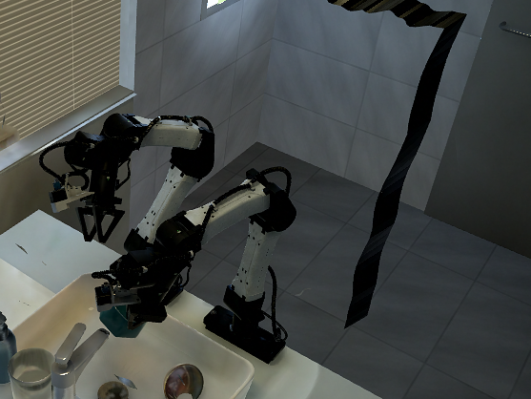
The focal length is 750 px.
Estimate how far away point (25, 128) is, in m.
2.285
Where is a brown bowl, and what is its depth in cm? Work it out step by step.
Pixel: (175, 384)
Endpoints: (183, 363), (183, 393)
Apparent size = 393 - 363 = 30 px
True size ~ 6.9 cm
Depth = focal length * true size / apparent size = 750 * 6.9 / 30 = 172.5 cm
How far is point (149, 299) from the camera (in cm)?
152.8
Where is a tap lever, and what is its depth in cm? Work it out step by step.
Pixel: (64, 348)
Endpoints: (58, 366), (80, 322)
Apparent size = sqrt((80 - 58)**2 + (366 - 322)**2) = 49 px
True size ~ 9.7 cm
Depth = focal length * true size / apparent size = 750 * 9.7 / 49 = 148.5 cm
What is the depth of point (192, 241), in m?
1.464
